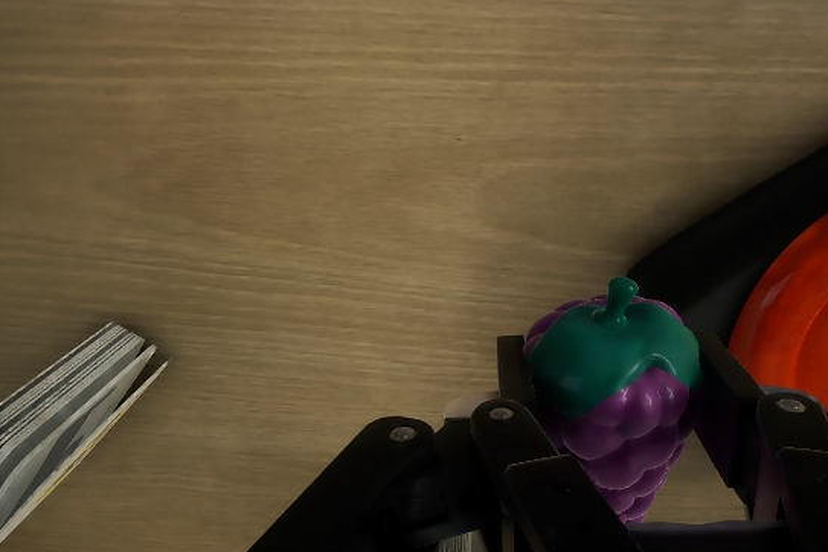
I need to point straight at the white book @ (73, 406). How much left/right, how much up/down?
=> Left: 20.1 centimeters / down: 5.9 centimeters
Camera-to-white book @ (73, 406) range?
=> 26.5 centimeters
